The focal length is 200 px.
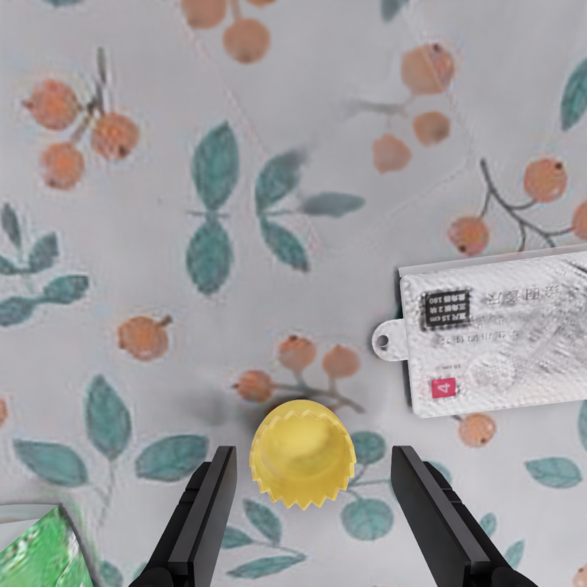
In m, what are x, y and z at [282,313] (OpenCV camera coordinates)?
(-0.006, 0.010, 0.102)

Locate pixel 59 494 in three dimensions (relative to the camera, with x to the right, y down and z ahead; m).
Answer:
(-0.134, 0.115, 0.114)

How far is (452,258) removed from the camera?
3.93 inches

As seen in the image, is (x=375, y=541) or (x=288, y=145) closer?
(x=288, y=145)

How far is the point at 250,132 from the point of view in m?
0.09

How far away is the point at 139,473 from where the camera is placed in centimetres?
11.3

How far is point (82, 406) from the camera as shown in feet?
0.35

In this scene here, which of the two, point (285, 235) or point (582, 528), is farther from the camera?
point (582, 528)

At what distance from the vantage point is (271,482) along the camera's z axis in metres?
0.09

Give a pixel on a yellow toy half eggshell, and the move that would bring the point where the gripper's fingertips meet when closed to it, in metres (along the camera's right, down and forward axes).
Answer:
[290, 449], offset (-0.011, 0.005, 0.014)

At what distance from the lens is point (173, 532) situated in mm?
60

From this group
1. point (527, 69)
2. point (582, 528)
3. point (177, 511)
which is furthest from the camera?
point (582, 528)

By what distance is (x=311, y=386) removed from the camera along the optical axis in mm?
107

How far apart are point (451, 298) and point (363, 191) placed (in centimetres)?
6.6

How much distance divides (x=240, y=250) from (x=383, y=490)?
0.16 metres

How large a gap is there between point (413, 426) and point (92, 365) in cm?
17.6

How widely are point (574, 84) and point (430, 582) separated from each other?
278 millimetres

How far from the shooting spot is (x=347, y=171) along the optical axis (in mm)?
94
